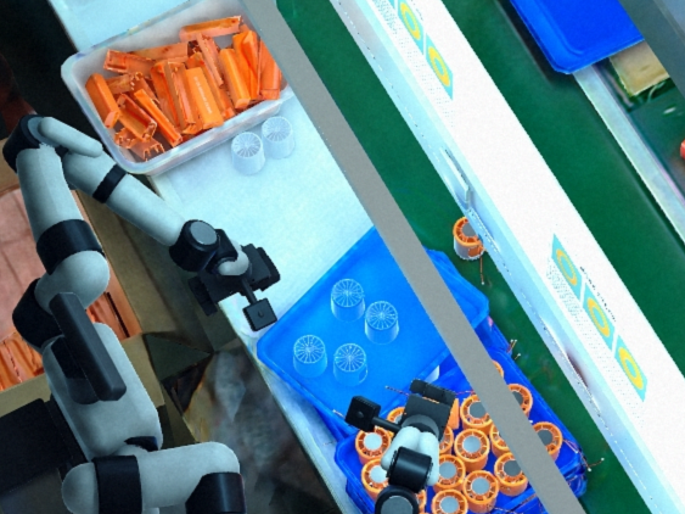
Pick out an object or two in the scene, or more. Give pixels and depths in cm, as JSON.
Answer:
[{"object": "clear housing", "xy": [343, 286], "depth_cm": 458.9}]

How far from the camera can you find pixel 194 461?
3.96 metres

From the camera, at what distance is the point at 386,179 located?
15.704ft

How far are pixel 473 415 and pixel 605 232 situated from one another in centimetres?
52.6

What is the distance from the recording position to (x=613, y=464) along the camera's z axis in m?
4.54

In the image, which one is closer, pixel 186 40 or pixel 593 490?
pixel 593 490

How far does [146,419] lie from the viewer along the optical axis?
397.2 cm

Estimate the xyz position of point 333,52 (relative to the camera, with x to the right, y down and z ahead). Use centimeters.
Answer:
(-1.5, -36.4, 490.5)

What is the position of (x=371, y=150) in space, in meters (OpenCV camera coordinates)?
(0.051, -0.187, 4.814)

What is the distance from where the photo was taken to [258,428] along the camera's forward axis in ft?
16.34

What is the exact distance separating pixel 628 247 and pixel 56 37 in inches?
63.28

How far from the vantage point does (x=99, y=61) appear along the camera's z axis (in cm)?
483.3

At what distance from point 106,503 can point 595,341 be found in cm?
74.2

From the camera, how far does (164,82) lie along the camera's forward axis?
475.1cm

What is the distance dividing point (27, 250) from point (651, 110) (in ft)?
4.12

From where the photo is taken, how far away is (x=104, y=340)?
13.206ft

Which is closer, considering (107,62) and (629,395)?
(629,395)

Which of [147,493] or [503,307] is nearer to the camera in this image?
[147,493]
